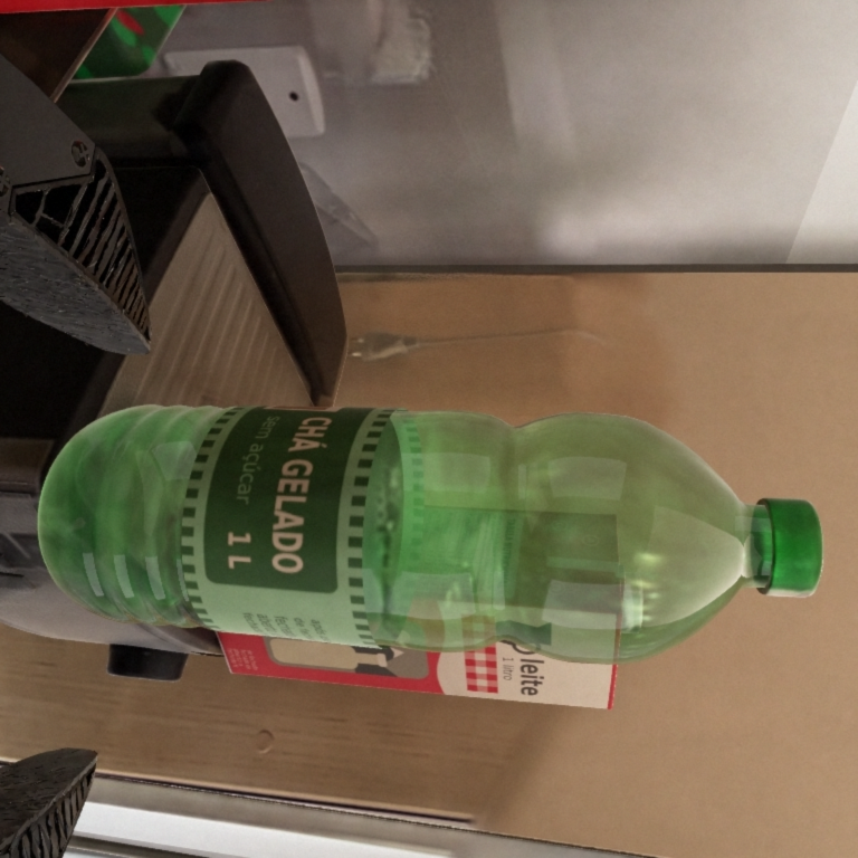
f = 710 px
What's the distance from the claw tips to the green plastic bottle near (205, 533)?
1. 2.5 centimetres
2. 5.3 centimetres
1
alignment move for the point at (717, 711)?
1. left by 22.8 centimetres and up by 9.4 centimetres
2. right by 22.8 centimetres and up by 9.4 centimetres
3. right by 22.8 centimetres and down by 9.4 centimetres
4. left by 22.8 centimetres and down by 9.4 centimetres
3
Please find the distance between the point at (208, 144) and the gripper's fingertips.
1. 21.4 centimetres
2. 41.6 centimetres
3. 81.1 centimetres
1
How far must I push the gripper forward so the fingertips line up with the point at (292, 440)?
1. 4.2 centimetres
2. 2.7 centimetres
2
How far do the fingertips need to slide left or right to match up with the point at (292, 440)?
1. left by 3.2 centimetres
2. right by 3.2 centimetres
2
